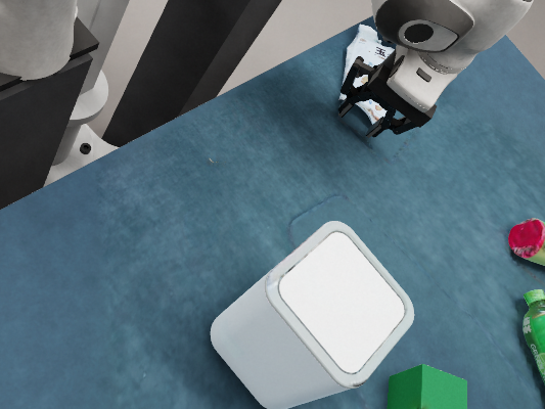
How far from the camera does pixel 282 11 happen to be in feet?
7.153

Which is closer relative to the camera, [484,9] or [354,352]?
[354,352]

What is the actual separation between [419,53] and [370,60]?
0.837ft

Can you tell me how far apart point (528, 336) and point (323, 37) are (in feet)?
4.898

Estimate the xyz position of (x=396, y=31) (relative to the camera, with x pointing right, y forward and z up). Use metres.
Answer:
(0.140, 0.724, 0.196)

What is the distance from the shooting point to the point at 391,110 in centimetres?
93.3

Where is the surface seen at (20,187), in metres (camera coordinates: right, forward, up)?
(-0.412, 1.055, 0.028)

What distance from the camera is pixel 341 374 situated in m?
0.609

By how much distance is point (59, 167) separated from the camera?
1.405 metres

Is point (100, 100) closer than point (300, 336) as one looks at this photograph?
No

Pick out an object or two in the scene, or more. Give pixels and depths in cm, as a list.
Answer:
- white bin (255,324): 65.0 cm

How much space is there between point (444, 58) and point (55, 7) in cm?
46.1

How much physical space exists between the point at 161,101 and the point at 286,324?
0.897 m

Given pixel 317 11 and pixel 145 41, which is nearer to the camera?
pixel 145 41

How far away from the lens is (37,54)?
0.755 m

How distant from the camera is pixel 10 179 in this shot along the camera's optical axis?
99.1cm

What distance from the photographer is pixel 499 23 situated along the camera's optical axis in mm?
731

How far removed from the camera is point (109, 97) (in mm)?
1704
